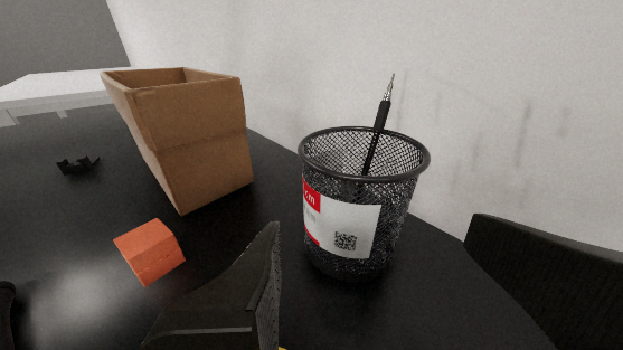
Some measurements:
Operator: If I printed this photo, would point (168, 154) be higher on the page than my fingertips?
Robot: Yes.
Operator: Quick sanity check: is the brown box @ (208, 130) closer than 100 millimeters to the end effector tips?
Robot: no
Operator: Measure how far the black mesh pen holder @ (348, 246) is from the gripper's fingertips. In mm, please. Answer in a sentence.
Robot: Distance is 43 millimeters.
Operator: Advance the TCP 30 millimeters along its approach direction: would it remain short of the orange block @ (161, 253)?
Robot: yes
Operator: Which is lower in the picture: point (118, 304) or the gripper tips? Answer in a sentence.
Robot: In the picture, point (118, 304) appears lower than the gripper tips.
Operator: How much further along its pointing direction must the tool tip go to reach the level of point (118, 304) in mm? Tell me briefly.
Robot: Approx. 30 millimeters.
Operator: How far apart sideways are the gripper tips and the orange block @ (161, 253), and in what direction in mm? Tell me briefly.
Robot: Roughly 152 millimeters left.
